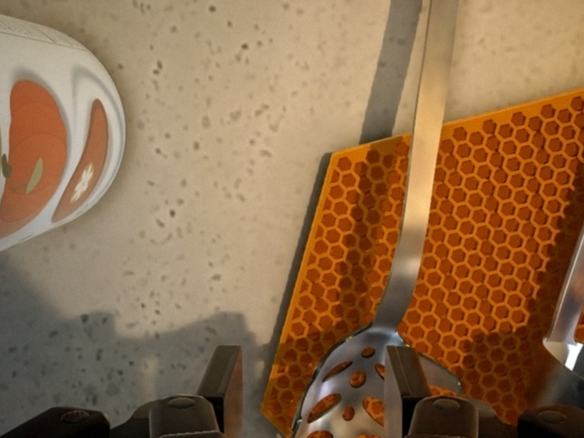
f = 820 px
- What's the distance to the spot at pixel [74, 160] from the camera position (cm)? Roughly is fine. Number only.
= 24
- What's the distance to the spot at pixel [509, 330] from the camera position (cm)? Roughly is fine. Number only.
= 29
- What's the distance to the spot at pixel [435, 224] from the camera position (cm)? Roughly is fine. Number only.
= 28
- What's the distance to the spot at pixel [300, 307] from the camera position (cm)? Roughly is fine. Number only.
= 29
